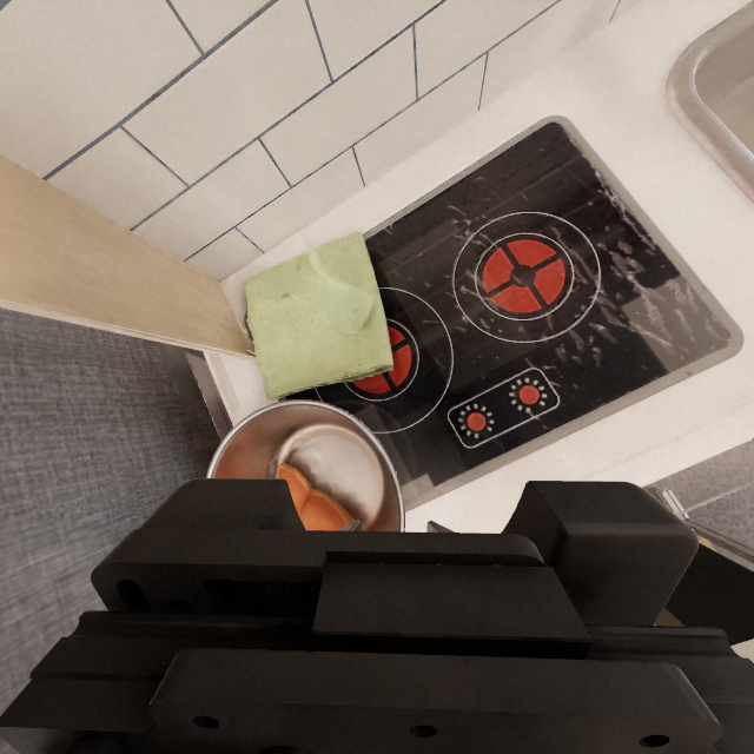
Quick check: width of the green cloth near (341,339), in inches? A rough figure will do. 4 in
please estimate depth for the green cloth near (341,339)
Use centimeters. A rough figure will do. 20 cm
